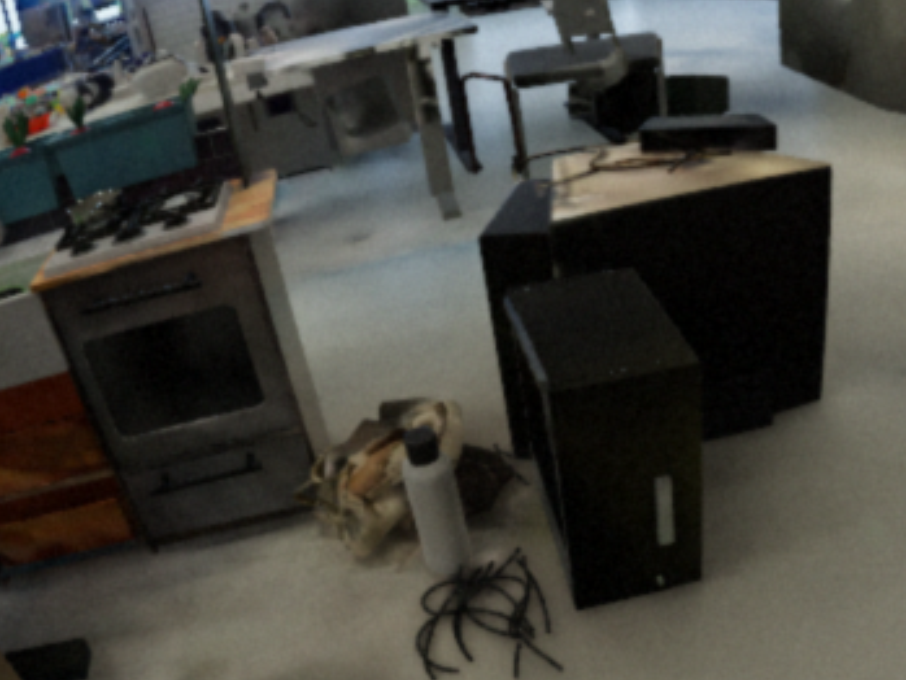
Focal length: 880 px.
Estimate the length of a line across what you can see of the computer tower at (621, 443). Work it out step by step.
Real size ~ 49.3 cm
Endpoints: (591, 272), (648, 593)
Size in pixels = sqrt((648 - 591)**2 + (593 - 272)**2) = 326 px
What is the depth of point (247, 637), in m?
1.330
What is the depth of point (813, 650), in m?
1.161
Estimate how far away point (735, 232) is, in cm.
138.7
